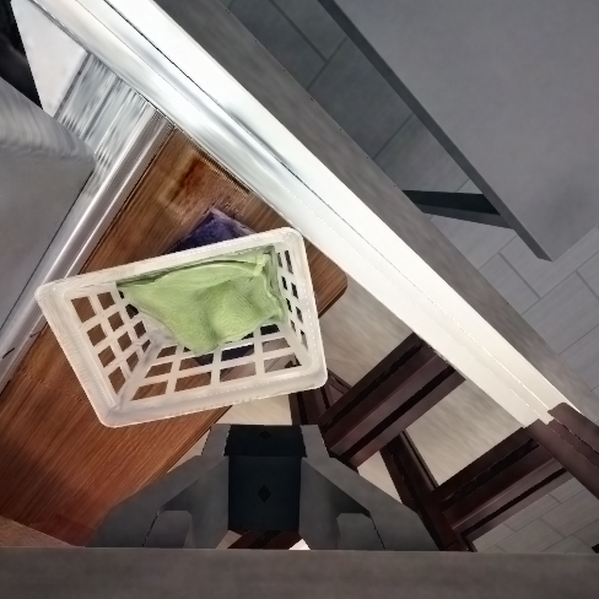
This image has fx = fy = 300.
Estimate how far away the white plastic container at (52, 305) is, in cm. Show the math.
Actual size ≈ 15.1 cm
Opposite edges: (67, 359), (315, 304)
Size in the image = √((315 − 67)² + (359 − 304)²) = 254 px
Distance = focal length × actual size / size in the image = 300 × 15.1 / 254 = 17.8 cm
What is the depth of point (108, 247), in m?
0.225
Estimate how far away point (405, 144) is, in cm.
99.5
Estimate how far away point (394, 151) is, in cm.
100.2
